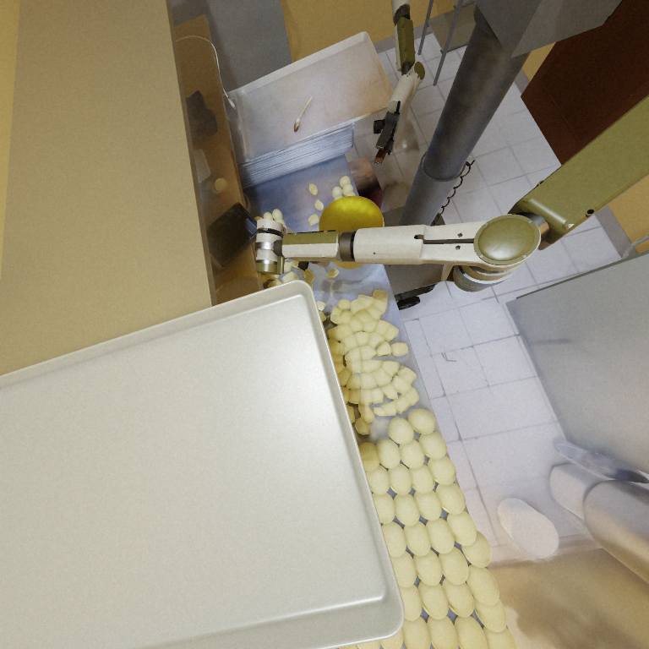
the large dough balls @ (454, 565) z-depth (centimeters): 56.3
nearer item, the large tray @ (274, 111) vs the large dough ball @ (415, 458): large dough ball
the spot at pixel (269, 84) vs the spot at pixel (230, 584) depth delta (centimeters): 64.1
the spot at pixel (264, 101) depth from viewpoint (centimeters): 86.0
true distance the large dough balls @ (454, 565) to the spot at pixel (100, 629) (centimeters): 79.0
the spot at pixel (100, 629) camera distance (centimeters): 24.0
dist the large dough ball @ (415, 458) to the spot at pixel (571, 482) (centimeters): 142.1
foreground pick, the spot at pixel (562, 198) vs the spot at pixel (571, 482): spot at pixel (562, 198)
